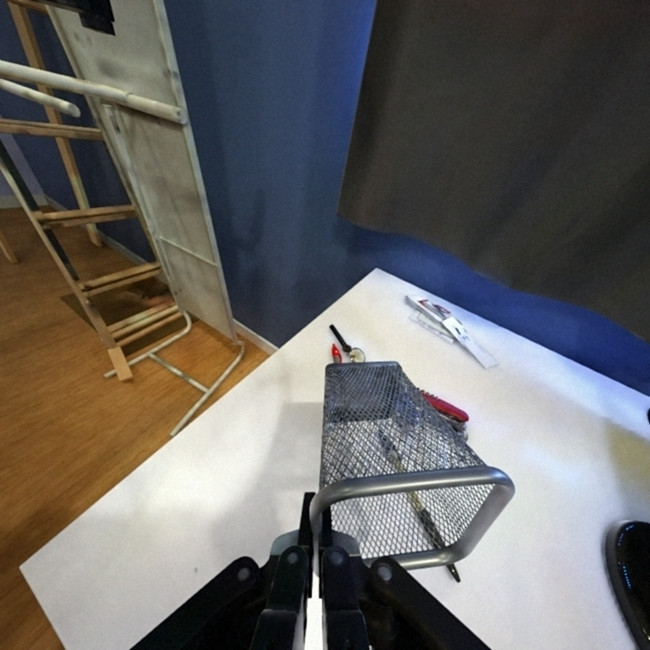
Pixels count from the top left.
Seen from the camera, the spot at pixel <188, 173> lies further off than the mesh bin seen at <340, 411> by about 39.3 cm.
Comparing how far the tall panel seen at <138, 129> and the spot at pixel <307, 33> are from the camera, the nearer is the spot at pixel <307, 33>.
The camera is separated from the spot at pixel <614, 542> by 25.2 cm.
